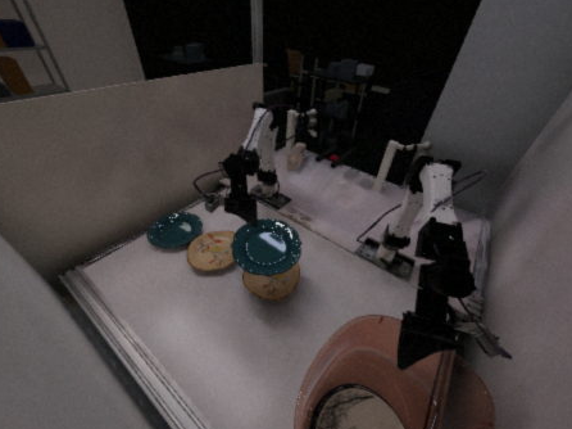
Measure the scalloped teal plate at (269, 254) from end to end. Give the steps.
Actual size ≈ 21.1 cm
Edge pixels: (230, 243), (301, 251)
Size in the image = √((301 - 230)² + (251 - 243)²) = 71 px
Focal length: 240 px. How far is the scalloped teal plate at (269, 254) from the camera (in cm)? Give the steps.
Depth = focal length × actual size / size in the image = 240 × 21.1 / 71 = 71.3 cm
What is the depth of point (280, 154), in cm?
161.7
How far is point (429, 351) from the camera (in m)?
0.457
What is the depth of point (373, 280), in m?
0.911
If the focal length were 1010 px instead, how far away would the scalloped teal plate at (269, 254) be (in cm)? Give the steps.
Depth = focal length × actual size / size in the image = 1010 × 21.1 / 71 = 300.2 cm
